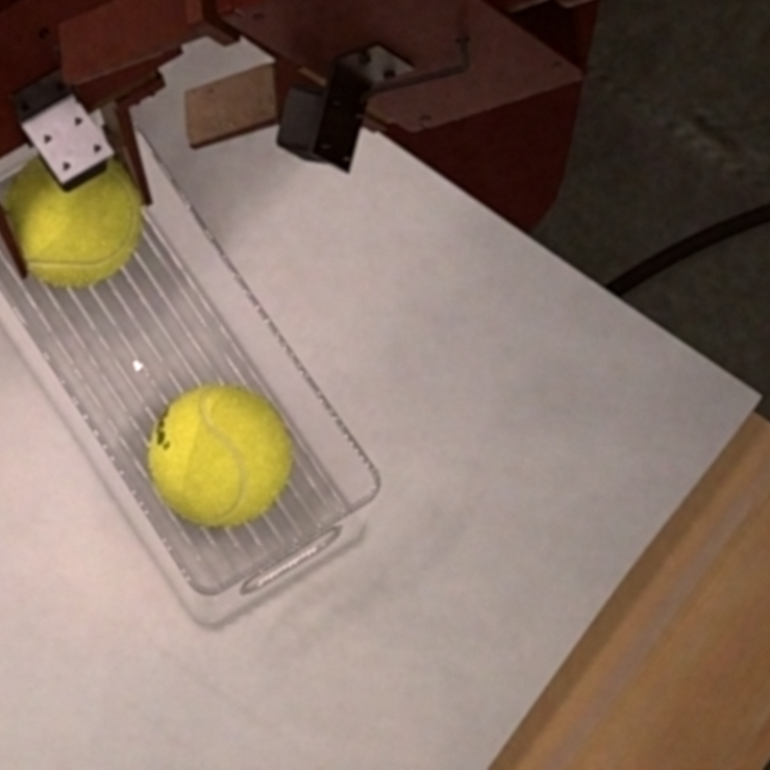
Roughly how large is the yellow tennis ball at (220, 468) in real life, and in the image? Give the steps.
True size ≈ 6.7 cm
Endpoints: (220, 382), (220, 529)
Apparent size = 529 - 382 = 147 px
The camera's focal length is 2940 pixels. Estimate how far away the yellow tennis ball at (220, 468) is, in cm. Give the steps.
Depth = focal length * true size / apparent size = 2940 * 6.7 / 147 = 134.0 cm
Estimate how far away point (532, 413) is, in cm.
140.7
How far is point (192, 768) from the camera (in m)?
1.349
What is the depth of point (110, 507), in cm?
139.2
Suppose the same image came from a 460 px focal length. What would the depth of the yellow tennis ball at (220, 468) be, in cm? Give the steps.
Depth = focal length * true size / apparent size = 460 * 6.7 / 147 = 21.0 cm
